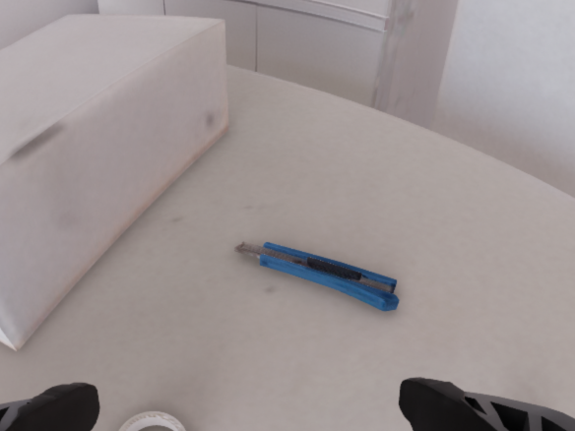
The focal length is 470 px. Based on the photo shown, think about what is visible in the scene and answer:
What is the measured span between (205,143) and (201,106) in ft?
0.146

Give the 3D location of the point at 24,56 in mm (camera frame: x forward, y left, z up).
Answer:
(405, 260, 173)

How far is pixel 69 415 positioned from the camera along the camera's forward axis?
89 mm

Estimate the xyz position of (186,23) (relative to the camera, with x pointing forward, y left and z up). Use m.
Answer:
(0.440, 0.098, 0.198)

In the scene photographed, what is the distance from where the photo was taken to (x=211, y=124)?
0.486m

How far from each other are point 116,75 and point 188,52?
0.292 feet

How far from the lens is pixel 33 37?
1.498ft

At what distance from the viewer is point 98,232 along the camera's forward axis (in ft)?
1.164

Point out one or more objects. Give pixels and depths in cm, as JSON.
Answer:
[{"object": "white box", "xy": [39, 115], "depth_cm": 29.1}, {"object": "blue box cutter", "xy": [356, 283], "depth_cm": 33.7}]

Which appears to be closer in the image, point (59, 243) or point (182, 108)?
point (59, 243)

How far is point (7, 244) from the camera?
0.864 feet

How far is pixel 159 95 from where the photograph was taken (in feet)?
1.262

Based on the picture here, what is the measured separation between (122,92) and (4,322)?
0.625 ft

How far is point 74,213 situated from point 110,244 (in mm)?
60

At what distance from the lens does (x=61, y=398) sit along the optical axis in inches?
3.46

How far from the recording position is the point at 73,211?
0.319 meters

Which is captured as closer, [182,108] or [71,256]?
[71,256]

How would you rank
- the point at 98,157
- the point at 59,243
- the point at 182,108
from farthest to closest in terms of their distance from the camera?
1. the point at 182,108
2. the point at 98,157
3. the point at 59,243
